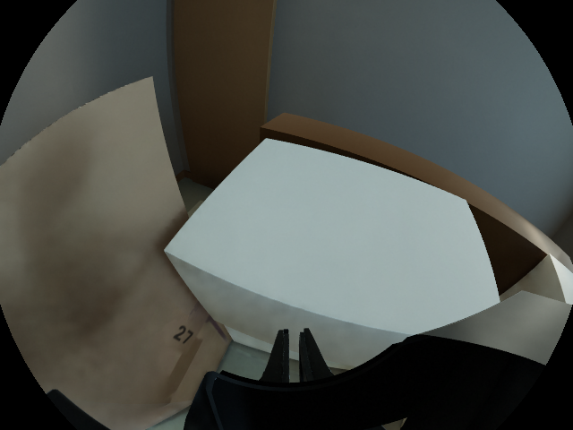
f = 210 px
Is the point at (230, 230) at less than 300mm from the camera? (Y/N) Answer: Y
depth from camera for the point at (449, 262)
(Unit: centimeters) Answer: 16.3cm.
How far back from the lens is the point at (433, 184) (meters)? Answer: That's 0.288m.
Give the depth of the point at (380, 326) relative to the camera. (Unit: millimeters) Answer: The point at (380, 326) sits about 121mm away.
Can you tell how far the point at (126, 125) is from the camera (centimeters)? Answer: Depth: 10.2cm.
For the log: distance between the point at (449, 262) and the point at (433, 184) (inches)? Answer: roughly 7.1in
